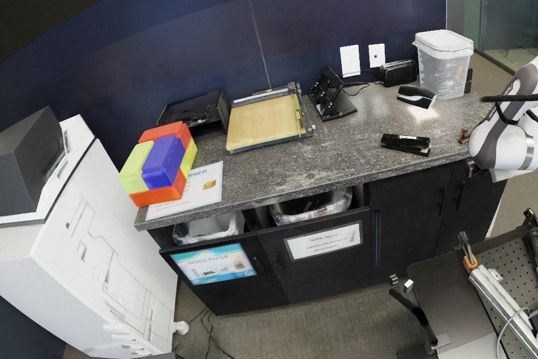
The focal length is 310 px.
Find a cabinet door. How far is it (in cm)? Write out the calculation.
Location: (343, 244)
Opposite edges: (274, 267), (370, 246)
Apparent size = √((370 - 274)² + (267 - 246)²) = 98 px
True size ≈ 39.8 cm
Depth = focal length · true size / apparent size = 310 · 39.8 / 98 = 125.9 cm
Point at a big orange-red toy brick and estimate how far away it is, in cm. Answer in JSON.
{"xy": [167, 195], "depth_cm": 95.0}
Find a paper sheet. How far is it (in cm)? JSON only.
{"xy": [205, 181], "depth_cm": 102.1}
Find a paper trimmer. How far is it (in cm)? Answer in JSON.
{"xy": [270, 127], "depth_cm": 112.3}
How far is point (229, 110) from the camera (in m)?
1.378
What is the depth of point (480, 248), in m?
0.767
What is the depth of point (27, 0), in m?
0.791
